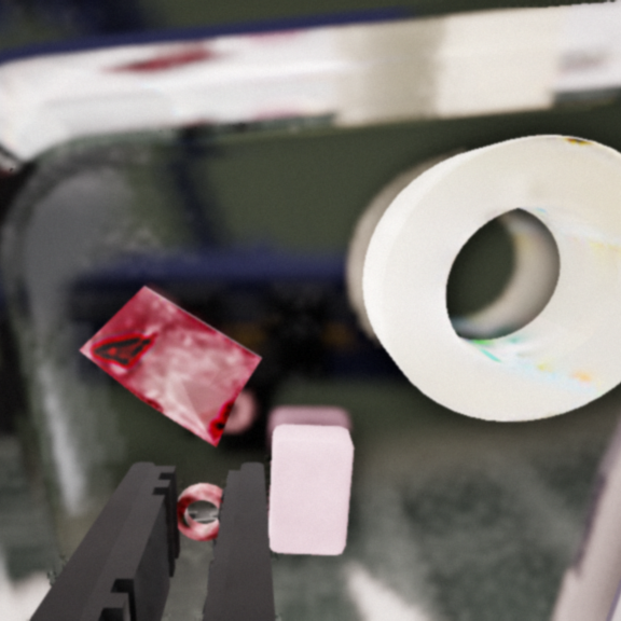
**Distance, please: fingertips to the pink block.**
2.6 cm.

